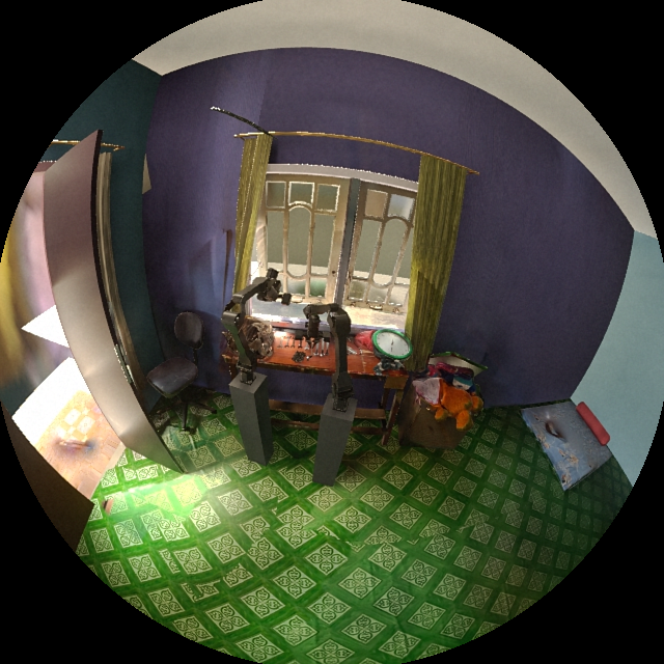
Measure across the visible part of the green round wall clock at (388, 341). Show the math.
Real size ~ 27.0 cm
Edge pixels: (373, 334), (411, 353)
Apparent size = sqrt((411 - 373)**2 + (353 - 334)**2) = 42 px
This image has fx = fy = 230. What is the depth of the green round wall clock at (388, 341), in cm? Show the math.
Distance from the camera = focal length * real size / apparent size = 230 * 27.0 / 42 = 147.9 cm
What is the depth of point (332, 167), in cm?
104.9
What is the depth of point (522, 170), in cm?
97.5
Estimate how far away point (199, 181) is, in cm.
108.5
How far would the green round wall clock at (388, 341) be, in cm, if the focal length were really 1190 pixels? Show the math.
Distance from the camera = focal length * real size / apparent size = 1190 * 27.0 / 42 = 765.0 cm
